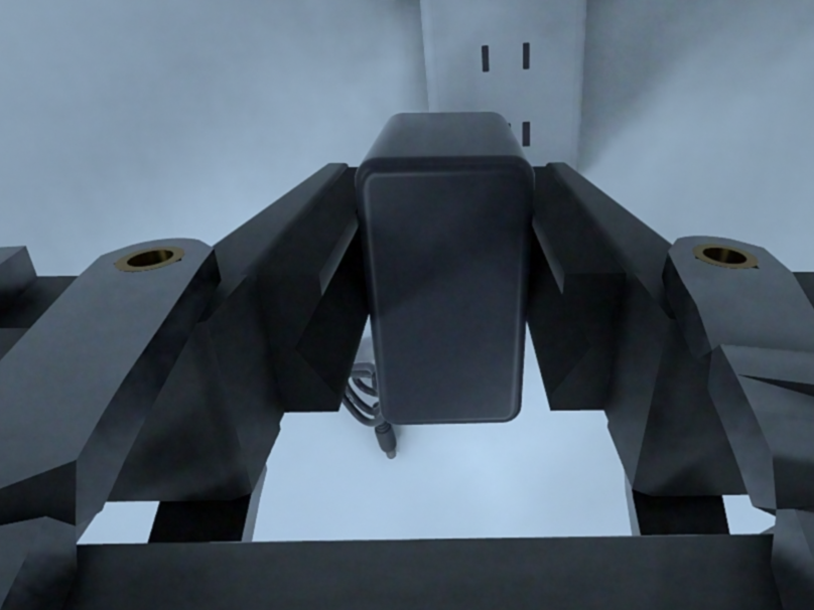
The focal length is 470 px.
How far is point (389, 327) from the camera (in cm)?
8.5
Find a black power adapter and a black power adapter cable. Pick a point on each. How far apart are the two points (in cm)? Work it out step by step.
Black power adapter: at (443, 270), depth ≈ 8.0 cm
Black power adapter cable: at (389, 445), depth ≈ 24.1 cm
Gap in the image plane ≈ 10.2 cm
Depth gap = 24.1 − 8.0 = 16.1 cm
Straight-line distance = √(gap in the image plane² + depth gap²) = √(10.2² + 16.1²) = 19.1 cm
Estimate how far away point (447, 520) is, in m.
0.28
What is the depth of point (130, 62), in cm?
17.2
